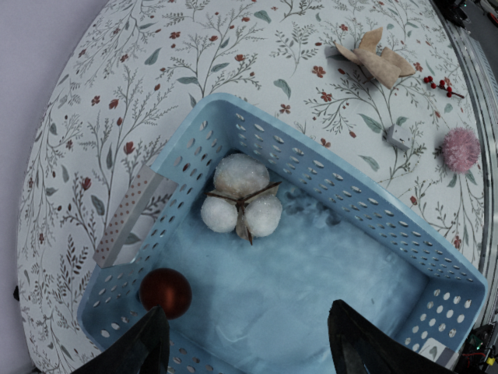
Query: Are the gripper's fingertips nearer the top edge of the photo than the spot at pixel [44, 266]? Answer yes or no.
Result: No.
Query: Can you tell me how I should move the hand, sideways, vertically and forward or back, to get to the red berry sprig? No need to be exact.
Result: Head 26 cm right, 14 cm up and 19 cm forward.
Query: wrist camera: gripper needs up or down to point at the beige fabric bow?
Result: Up in the wrist-cam view.
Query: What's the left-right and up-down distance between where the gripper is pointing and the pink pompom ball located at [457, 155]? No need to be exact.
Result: Slide 24 cm right and 6 cm up.
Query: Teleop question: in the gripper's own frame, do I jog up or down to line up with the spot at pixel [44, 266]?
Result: In the tool frame, the vertical direction toward the spot at pixel [44, 266] is down.
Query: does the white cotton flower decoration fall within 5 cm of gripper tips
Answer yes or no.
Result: No
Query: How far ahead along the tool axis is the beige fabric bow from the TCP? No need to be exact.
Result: Looks like 14 cm.
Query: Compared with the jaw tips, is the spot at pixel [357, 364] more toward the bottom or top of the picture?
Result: The spot at pixel [357, 364] is nearer the bottom of the picture than the jaw tips.
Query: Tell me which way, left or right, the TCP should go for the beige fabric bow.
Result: It's right for the beige fabric bow.
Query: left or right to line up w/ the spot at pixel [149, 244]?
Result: Left, as far as I can tell.
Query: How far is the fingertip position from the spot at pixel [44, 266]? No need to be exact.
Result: 32 cm from the fingertips.
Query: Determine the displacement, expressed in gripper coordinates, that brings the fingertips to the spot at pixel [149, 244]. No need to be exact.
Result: The fingertips will meet the spot at pixel [149, 244] after a gripper-frame move of 8 cm left, 2 cm down and 8 cm forward.
